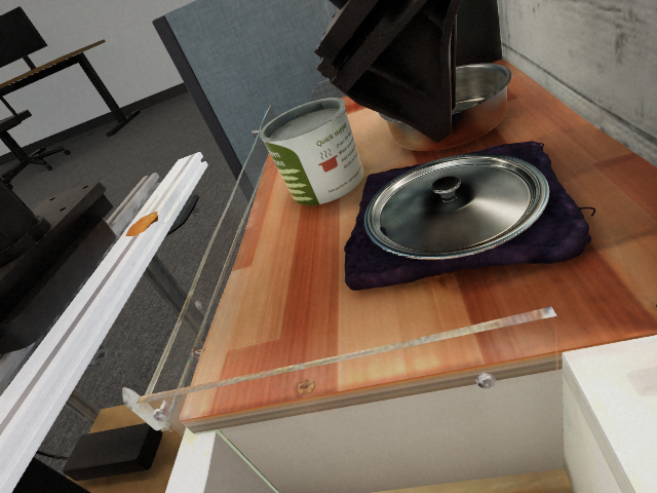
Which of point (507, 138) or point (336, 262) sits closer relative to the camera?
point (336, 262)

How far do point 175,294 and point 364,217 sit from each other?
37.6 cm

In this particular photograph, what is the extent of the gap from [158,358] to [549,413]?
105.8cm

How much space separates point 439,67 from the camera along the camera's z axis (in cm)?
22.6

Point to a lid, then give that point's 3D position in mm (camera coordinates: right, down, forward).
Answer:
[423,227], at (48, -10, 206)

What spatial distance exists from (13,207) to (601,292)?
373mm

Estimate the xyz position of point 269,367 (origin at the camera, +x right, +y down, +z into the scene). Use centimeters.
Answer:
(-2.7, 5.6, 18.7)

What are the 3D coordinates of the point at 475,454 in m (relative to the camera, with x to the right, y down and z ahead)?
(0.070, 0.099, 0.192)

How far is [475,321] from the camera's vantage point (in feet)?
0.55

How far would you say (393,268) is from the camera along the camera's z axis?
194 millimetres

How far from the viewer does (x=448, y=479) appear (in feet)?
0.68

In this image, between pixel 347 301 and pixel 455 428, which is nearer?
pixel 455 428

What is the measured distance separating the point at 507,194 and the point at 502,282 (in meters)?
0.05

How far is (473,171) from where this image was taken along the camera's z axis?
23.2 cm

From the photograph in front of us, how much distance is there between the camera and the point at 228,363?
0.652ft

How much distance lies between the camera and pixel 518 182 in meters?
0.21

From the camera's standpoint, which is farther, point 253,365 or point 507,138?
point 507,138

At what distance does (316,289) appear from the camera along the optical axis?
21.9cm
